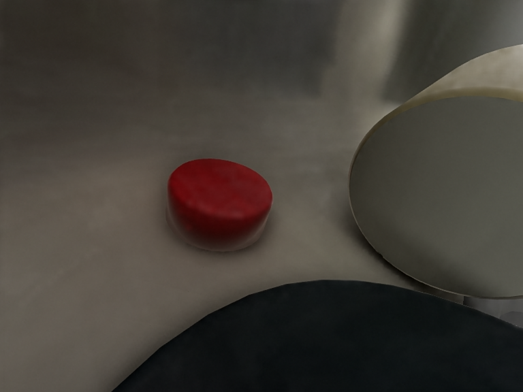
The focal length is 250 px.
distance camera the red bottle cap
0.072 m
What's the grasp width for the red bottle cap?
0.031 m
